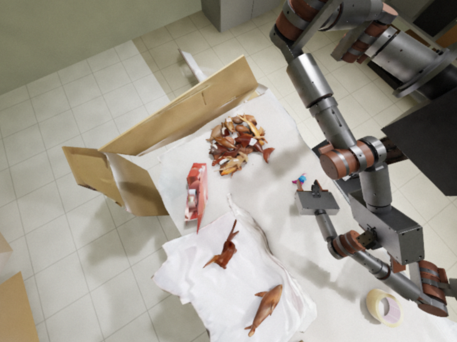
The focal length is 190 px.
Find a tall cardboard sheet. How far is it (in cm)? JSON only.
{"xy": [214, 94], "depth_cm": 87.3}
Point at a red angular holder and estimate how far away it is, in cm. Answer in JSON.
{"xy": [197, 175], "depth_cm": 85.6}
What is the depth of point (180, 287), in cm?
75.3
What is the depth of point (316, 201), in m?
0.74
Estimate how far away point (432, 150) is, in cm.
57.5
